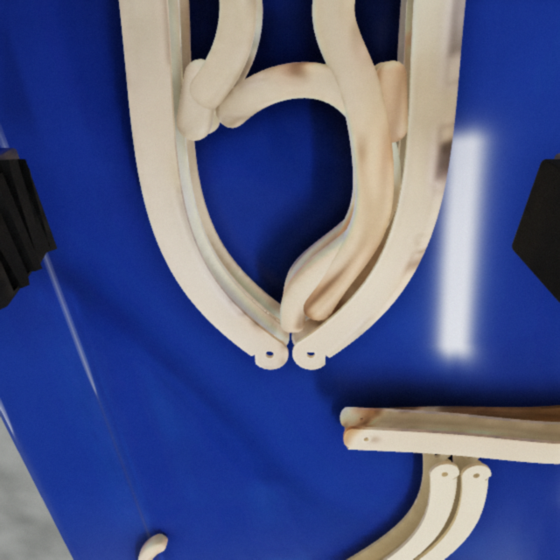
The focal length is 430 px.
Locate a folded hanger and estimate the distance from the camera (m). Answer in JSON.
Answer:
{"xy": [395, 244], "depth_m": 0.104}

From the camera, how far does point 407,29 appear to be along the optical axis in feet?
0.302

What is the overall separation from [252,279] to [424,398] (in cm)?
7.5

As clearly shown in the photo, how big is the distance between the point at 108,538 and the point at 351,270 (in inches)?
6.79

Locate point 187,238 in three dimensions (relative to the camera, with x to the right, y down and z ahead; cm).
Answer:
(-2.3, -1.0, 10.5)

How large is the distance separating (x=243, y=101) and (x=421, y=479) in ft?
0.504

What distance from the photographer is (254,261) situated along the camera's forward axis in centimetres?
12.9

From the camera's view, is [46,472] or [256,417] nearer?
[256,417]

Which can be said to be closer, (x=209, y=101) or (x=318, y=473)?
(x=209, y=101)

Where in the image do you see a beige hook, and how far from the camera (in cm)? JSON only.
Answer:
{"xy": [154, 544], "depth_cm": 18.0}

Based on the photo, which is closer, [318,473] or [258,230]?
[258,230]

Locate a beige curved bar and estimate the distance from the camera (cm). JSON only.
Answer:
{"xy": [422, 525], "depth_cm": 16.6}

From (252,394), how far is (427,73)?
11.1cm

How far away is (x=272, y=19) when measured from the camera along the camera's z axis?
102mm

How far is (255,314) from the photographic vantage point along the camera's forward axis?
0.405 feet

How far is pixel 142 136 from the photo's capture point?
9.5cm

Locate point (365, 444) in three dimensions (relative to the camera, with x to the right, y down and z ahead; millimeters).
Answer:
(27, 51, 135)

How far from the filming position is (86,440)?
16.5 cm

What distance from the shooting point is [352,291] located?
119 millimetres

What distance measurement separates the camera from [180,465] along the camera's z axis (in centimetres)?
16.7
